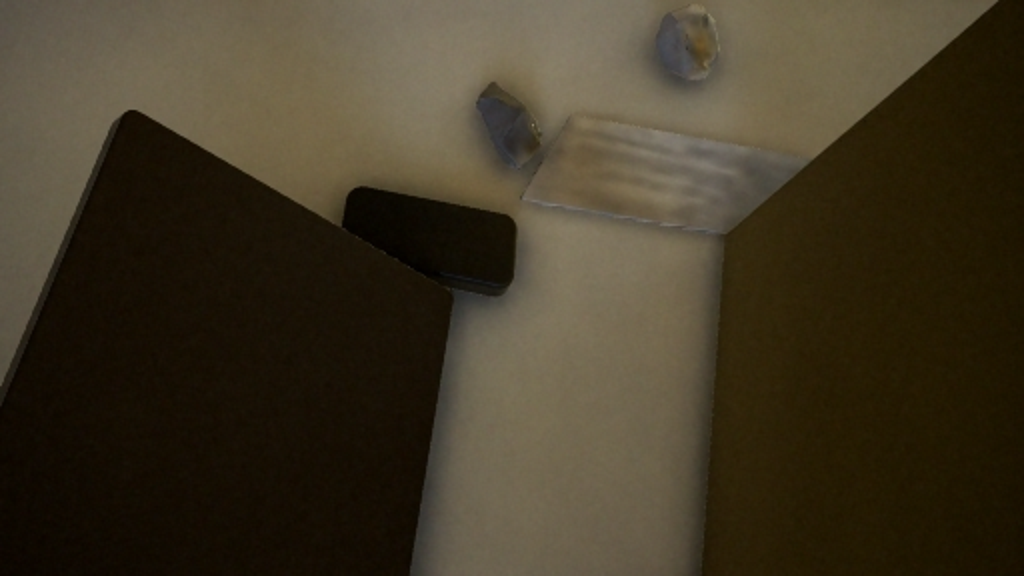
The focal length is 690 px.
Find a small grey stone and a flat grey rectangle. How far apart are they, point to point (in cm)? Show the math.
Small grey stone: at (515, 135), depth ≈ 34.5 cm
Flat grey rectangle: at (711, 181), depth ≈ 37.6 cm
Difference across the image ≈ 10.8 cm
Depth difference = 37.6 - 34.5 = 3.1 cm
Distance = sqrt(difference across the image^2 + depth difference^2) = sqrt(10.8^2 + 3.1^2) = 11.2 cm
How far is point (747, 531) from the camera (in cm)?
26.9
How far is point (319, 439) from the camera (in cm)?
24.8
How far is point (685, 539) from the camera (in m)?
0.304
